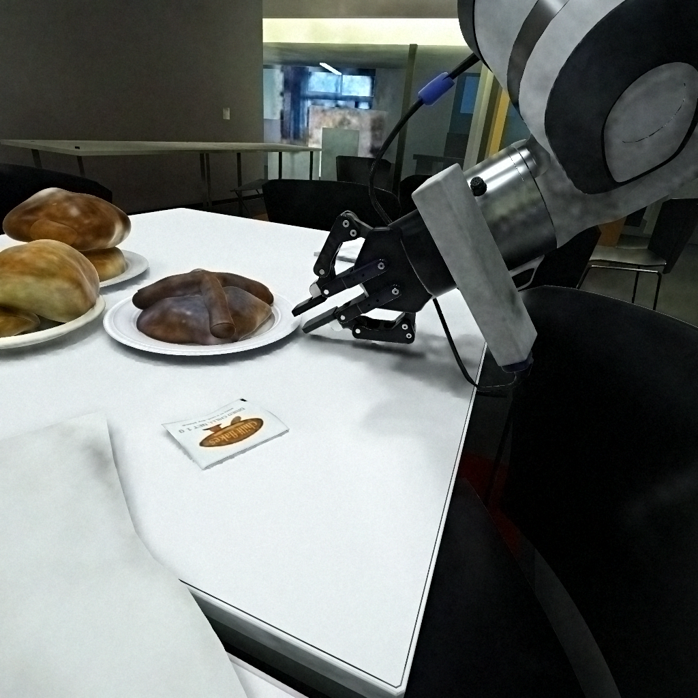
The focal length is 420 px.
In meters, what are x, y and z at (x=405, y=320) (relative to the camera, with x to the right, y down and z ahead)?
(0.051, -0.026, 0.380)

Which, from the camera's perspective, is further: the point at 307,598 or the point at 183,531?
the point at 183,531

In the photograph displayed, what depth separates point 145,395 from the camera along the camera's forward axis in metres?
0.309

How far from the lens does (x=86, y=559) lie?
188mm

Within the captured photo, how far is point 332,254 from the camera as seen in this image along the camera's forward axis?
1.197ft

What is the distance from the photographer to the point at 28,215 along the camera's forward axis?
1.489 feet

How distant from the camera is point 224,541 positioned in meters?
0.207

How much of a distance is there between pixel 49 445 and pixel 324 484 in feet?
0.530

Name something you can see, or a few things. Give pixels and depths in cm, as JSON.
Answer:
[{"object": "dark brown bread", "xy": [177, 305], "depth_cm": 38.8}, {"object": "small golden bread", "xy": [60, 266], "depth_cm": 36.0}, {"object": "large brown bread", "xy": [108, 226], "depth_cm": 48.5}, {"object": "white plate", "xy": [137, 262], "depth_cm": 55.9}]

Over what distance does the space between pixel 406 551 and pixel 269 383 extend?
6.88 inches

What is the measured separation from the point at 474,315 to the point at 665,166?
0.501 ft

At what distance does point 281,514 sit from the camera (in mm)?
224

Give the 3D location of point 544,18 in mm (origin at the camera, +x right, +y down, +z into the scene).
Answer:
(102, -171, 217)

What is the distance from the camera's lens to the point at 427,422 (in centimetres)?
30.8

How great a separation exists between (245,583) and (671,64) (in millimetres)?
311

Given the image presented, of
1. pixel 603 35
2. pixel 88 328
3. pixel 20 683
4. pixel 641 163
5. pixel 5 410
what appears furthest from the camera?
pixel 88 328

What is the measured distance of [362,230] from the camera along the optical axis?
14.16 inches
